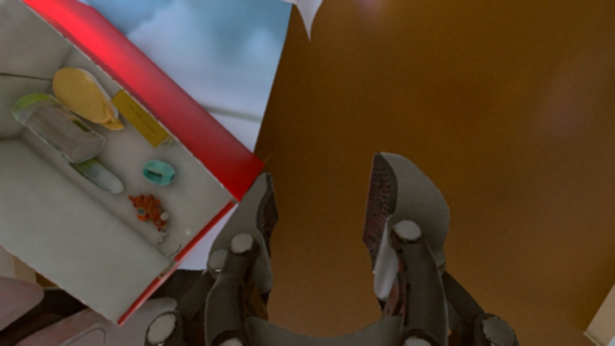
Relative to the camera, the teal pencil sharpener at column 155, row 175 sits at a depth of 0.31 meters.
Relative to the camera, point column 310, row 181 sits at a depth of 1.09 meters.
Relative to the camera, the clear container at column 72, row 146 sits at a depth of 0.28 meters.
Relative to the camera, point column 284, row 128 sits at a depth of 1.03 meters.
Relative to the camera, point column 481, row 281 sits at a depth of 1.16 meters.
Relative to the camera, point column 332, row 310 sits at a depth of 1.26 meters.
